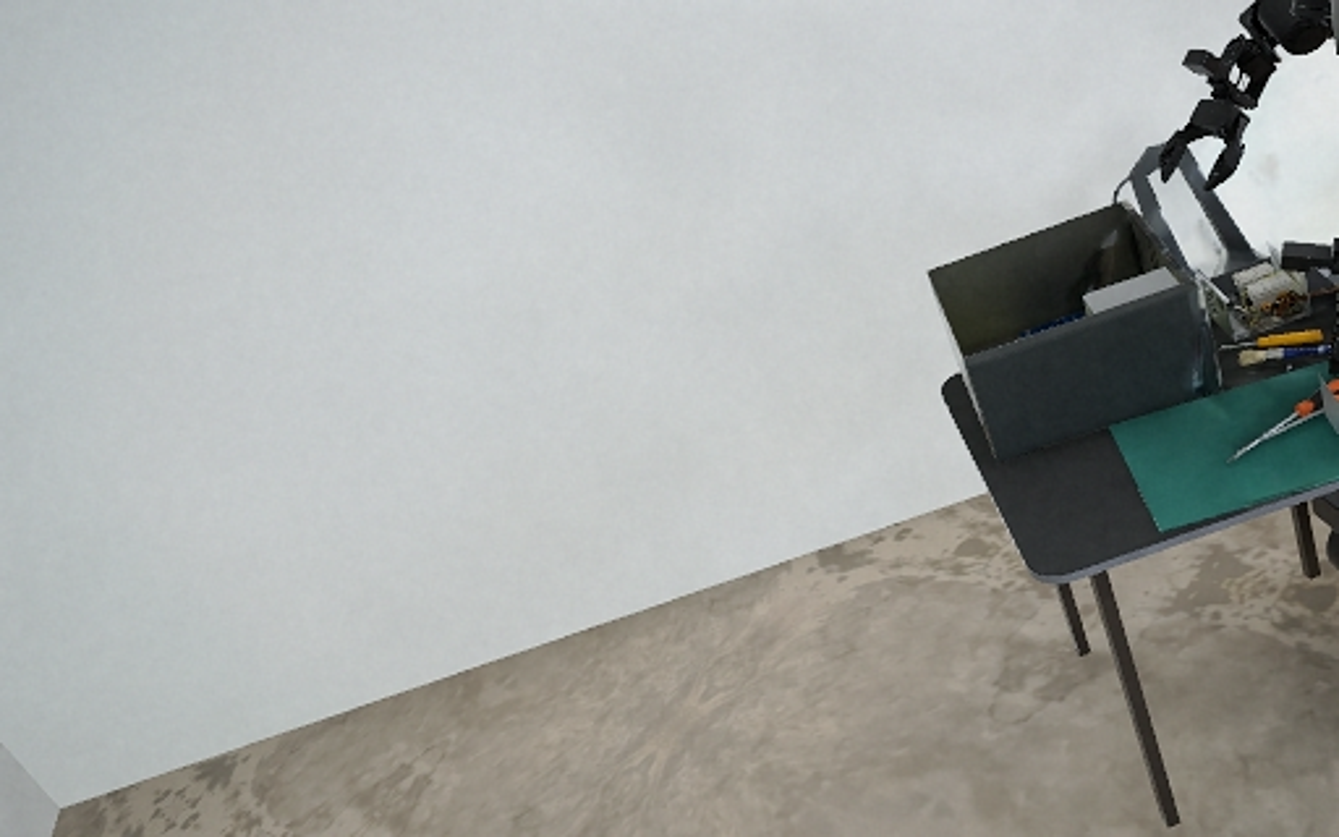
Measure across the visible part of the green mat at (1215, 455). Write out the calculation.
Physical size ≈ 31.2 cm
Edge pixels: (1135, 479), (1330, 421)
Size in pixels = √((1330 - 1135)² + (479 - 421)²) = 203 px
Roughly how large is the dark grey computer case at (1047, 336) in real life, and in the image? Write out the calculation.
Physical size ≈ 40.9 cm
Edge pixels: (960, 366), (1200, 286)
Size in pixels = √((1200 - 960)² + (366 - 286)²) = 253 px
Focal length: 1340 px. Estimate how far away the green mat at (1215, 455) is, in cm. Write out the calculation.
Depth = focal length · physical size / size in pixels = 1340 · 31.2 / 203 = 206.0 cm
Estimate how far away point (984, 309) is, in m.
2.67
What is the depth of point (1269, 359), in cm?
231.3
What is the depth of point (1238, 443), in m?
2.17
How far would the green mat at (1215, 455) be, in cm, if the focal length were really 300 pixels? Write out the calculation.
Depth = focal length · physical size / size in pixels = 300 · 31.2 / 203 = 46.1 cm
